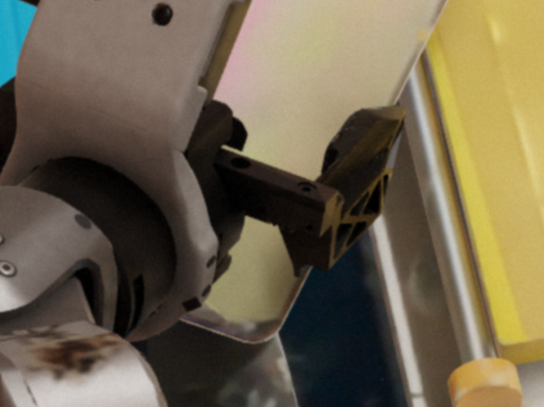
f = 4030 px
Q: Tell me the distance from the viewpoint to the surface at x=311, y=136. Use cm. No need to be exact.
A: 115
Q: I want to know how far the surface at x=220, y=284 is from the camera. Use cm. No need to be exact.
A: 113
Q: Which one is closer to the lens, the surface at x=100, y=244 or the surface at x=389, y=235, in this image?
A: surface at x=100, y=244
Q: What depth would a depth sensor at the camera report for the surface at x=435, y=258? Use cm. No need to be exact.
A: 119
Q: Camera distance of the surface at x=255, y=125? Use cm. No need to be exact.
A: 116
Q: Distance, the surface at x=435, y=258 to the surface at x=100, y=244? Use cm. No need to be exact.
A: 19
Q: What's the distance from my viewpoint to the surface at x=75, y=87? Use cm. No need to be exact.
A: 105
